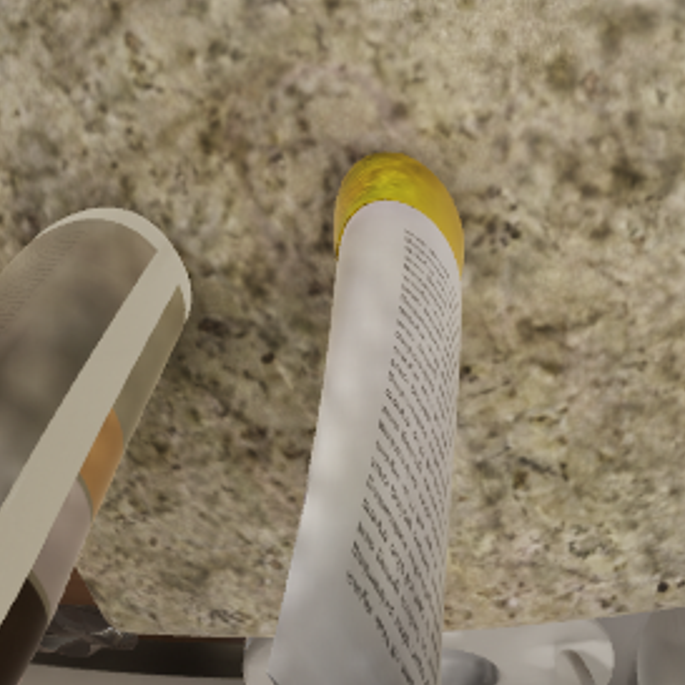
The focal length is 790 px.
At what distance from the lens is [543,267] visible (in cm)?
22.2

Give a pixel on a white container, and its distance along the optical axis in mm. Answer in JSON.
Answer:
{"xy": [334, 661], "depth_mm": 82}

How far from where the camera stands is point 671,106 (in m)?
0.193

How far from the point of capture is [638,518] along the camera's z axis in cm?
27.2

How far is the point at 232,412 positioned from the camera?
0.857 feet

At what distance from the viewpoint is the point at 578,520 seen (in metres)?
0.274

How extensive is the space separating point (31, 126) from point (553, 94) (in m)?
0.148

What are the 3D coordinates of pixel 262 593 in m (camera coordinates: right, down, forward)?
(-0.033, 0.101, 0.310)

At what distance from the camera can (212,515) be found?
0.946 ft

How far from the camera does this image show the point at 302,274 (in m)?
0.231

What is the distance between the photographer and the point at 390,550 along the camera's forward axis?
0.105m

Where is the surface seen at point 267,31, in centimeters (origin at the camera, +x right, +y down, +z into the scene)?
(-2.1, -8.0, 19.4)
